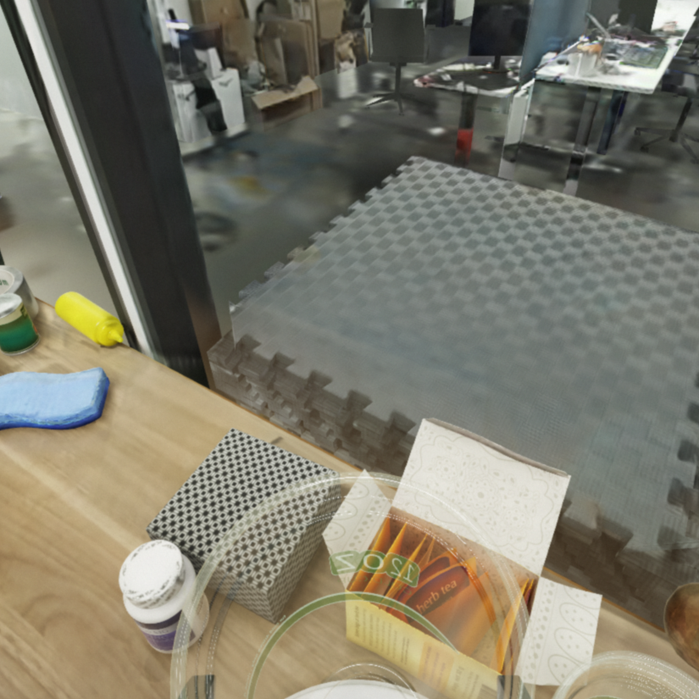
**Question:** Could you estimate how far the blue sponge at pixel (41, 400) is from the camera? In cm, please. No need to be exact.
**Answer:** about 54 centimeters

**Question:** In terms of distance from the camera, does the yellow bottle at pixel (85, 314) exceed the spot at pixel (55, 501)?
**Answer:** yes

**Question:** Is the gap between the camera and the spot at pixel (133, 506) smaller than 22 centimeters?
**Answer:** no

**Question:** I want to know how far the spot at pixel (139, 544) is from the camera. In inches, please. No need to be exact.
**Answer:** about 18 inches

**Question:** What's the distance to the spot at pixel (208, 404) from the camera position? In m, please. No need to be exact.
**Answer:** about 0.57 meters

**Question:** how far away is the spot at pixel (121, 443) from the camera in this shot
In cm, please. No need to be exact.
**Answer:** about 53 centimeters

